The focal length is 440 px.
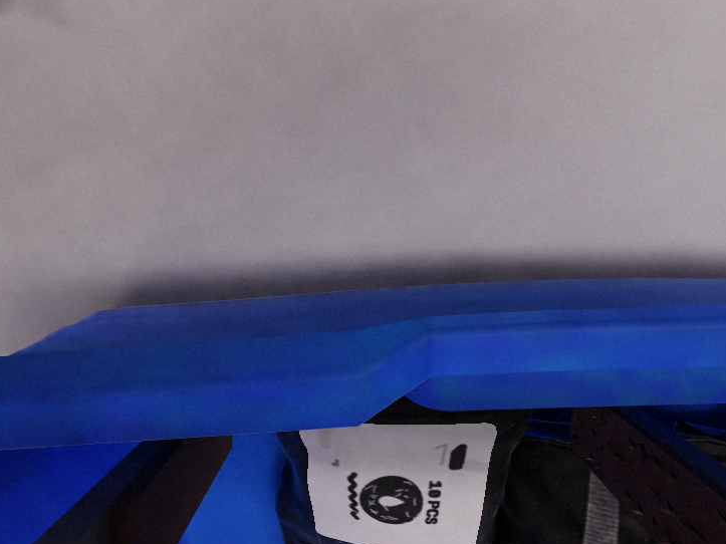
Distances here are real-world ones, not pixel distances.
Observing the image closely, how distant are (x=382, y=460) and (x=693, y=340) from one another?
0.272 ft

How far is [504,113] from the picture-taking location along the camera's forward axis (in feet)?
0.41

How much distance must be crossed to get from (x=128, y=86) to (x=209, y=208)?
0.04 metres

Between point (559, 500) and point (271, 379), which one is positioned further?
point (559, 500)

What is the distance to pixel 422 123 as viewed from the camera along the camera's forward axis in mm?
125

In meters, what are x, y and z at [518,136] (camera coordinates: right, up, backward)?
(0.044, 0.039, -0.126)

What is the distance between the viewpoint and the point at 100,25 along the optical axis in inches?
4.52

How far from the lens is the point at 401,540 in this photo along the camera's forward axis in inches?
5.78

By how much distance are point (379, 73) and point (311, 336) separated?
0.264 ft

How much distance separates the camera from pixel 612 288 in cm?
12.3

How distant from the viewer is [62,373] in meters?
0.07

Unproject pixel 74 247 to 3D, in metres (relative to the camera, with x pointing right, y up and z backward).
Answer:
(-0.092, 0.008, -0.142)

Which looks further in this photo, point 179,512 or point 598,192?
point 598,192

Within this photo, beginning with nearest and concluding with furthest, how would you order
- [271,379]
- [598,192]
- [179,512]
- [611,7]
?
[271,379]
[179,512]
[611,7]
[598,192]

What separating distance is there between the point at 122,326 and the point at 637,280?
0.15m

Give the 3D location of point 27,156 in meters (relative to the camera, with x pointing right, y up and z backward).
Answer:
(-0.098, 0.034, -0.129)

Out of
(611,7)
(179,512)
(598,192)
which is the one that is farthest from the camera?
(598,192)

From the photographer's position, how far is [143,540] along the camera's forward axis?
74mm

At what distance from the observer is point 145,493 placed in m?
0.07

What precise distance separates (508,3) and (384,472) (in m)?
0.13

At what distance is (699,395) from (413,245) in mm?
82

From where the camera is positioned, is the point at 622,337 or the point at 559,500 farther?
the point at 559,500

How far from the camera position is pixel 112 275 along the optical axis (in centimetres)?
14.6
